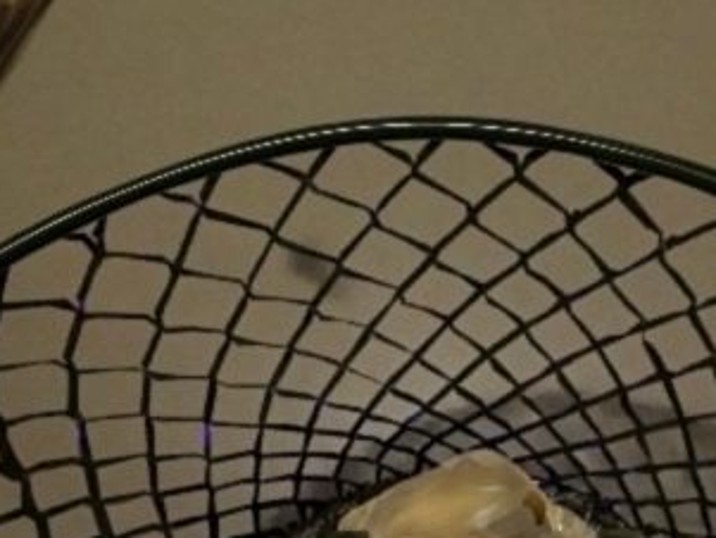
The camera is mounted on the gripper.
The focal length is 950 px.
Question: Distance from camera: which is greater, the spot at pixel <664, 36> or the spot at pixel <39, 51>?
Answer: the spot at pixel <39, 51>

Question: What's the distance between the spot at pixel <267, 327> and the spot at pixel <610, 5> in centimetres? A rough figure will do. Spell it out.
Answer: twelve centimetres

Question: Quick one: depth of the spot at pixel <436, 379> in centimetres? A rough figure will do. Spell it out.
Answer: twenty-two centimetres

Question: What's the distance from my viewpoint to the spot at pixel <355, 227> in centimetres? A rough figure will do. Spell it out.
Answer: twenty-four centimetres

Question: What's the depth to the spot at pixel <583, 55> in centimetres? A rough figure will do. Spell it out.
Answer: twenty-four centimetres

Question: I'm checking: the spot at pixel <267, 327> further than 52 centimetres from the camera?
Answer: no

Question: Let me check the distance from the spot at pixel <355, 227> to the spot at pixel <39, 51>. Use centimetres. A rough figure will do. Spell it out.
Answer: twelve centimetres

